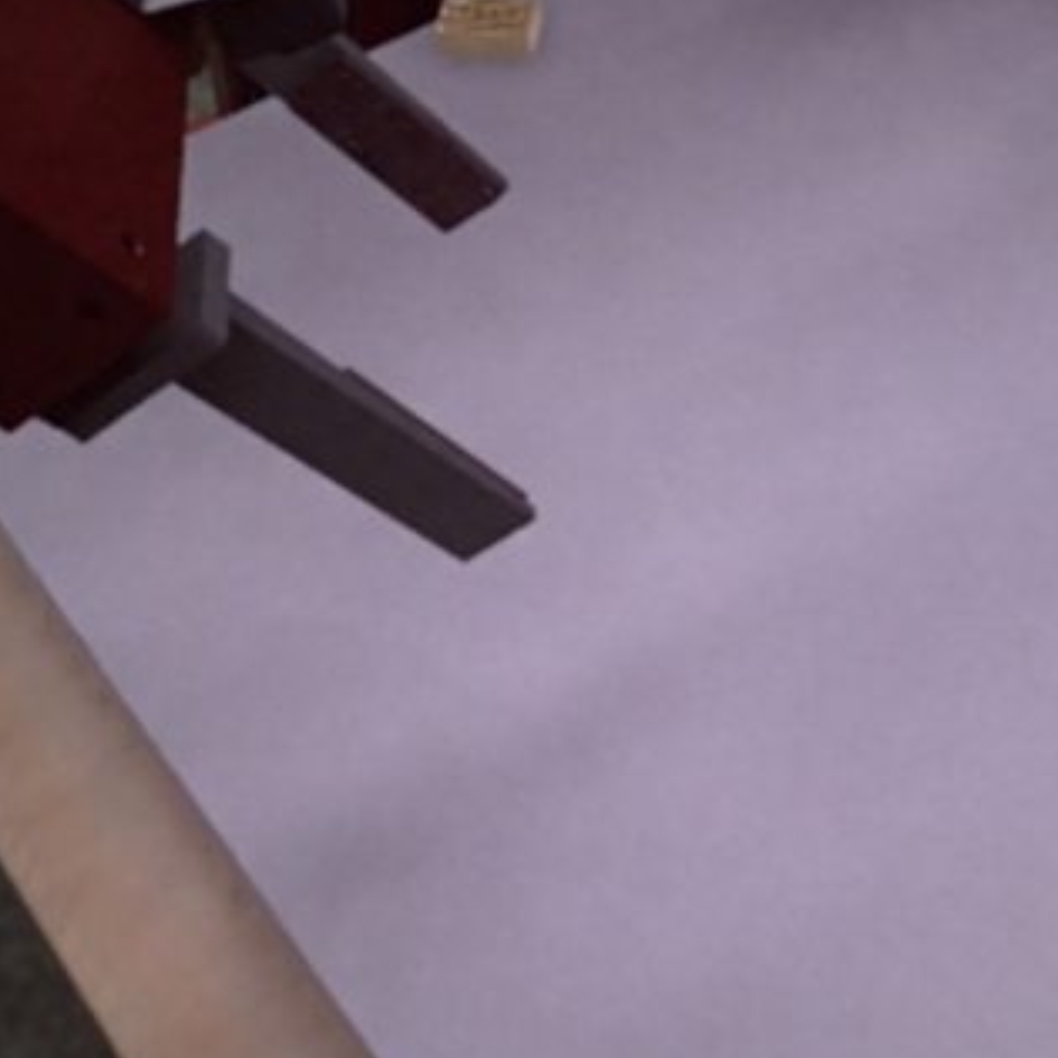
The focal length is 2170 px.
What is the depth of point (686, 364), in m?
0.643
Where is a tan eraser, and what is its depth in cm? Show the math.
Location: (465, 28)
Edge pixels: (437, 22), (540, 29)
Apparent size = √((540 − 437)² + (29 − 22)²) = 103 px
Physical size ≈ 3.6 cm
Distance from the camera = focal length × physical size ÷ apparent size = 2170 × 3.6 ÷ 103 = 75.8 cm
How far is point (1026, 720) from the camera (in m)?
0.550
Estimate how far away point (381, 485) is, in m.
0.433
